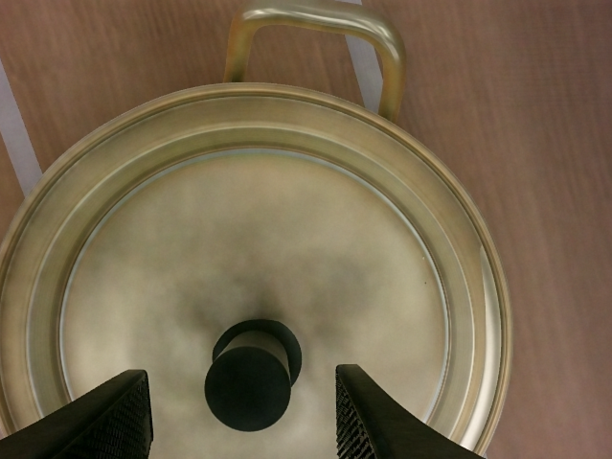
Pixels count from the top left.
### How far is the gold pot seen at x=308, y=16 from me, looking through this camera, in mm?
108

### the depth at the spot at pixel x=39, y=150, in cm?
20.0

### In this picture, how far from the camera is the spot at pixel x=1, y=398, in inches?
5.4

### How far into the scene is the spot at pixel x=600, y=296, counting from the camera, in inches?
8.5

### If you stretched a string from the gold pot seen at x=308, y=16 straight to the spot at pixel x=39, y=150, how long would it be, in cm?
15.4

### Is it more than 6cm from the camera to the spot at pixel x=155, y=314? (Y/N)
Y

